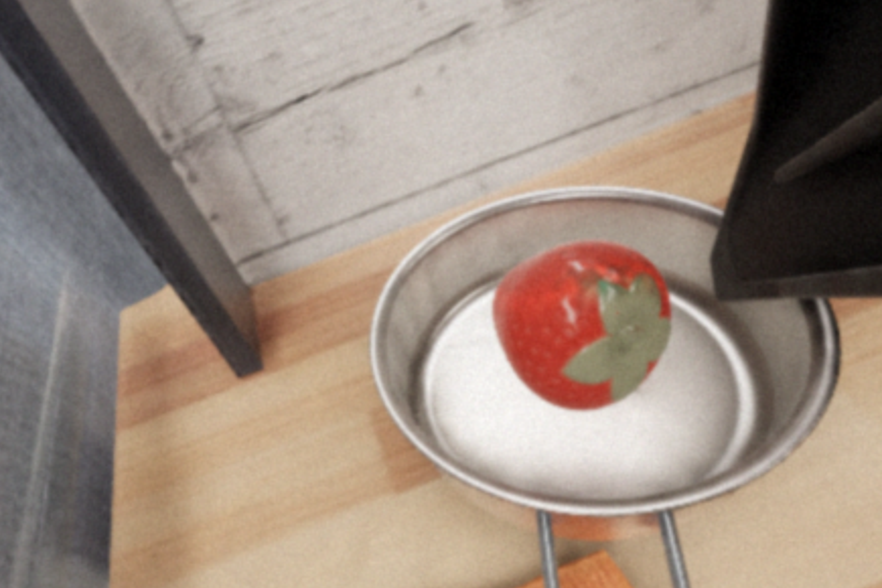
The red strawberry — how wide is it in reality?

~1.5 in.

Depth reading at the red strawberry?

~4.3 in.

